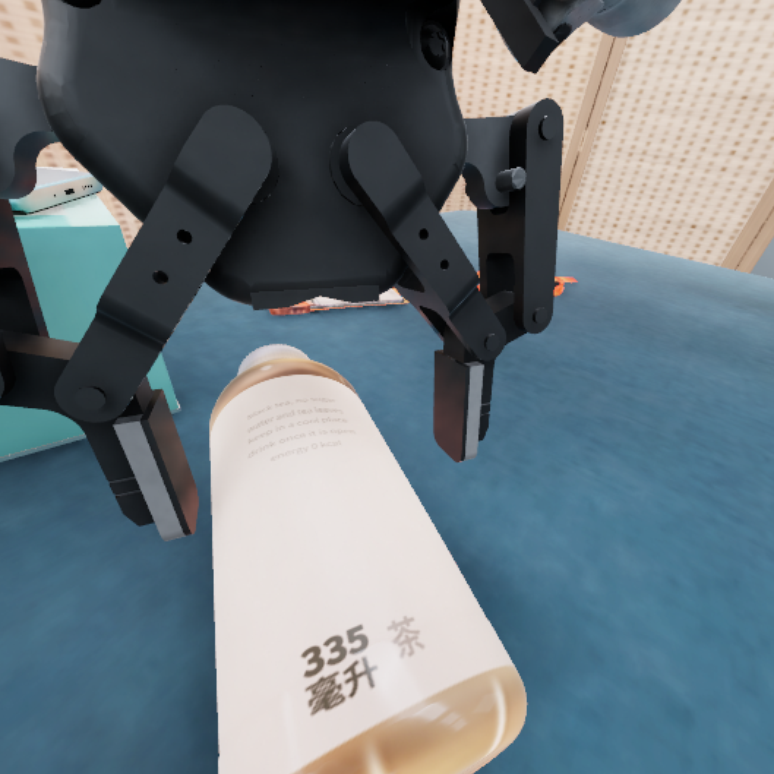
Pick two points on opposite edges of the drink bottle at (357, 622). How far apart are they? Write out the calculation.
Actual size ≈ 6.1 cm
Edges: (215, 626), (486, 619)
Size in pixels = sqrt((486 - 215)^2 + (626 - 619)^2) = 271 px
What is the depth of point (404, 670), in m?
0.067
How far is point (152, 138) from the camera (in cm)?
6.6
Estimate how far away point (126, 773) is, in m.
0.099
